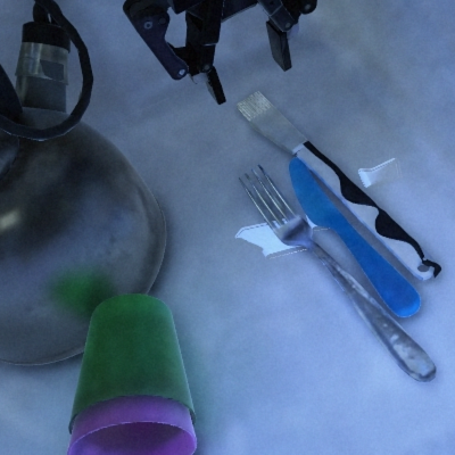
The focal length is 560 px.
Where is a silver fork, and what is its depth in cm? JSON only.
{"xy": [403, 341], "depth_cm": 37.4}
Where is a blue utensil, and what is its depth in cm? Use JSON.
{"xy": [385, 281], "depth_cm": 39.2}
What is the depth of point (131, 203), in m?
0.413
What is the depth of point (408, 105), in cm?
46.9
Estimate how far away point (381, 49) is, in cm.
48.4
